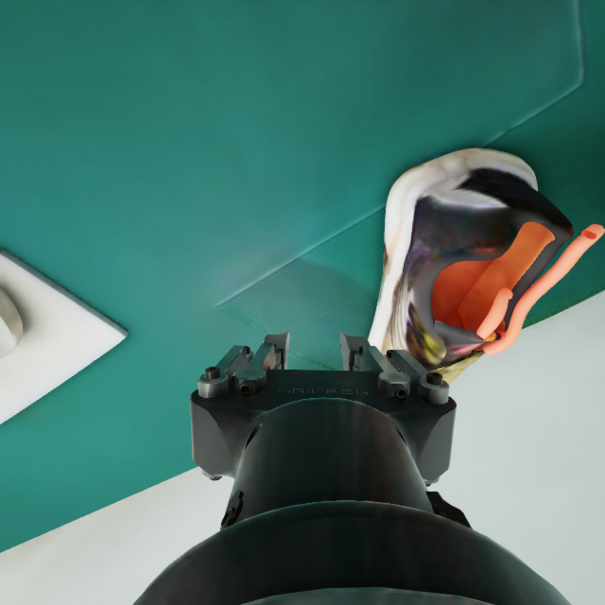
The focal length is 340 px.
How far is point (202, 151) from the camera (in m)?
0.25
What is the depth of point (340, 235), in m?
0.30
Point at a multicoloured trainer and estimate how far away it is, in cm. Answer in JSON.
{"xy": [461, 282], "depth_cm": 31.1}
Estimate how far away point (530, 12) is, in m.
0.22
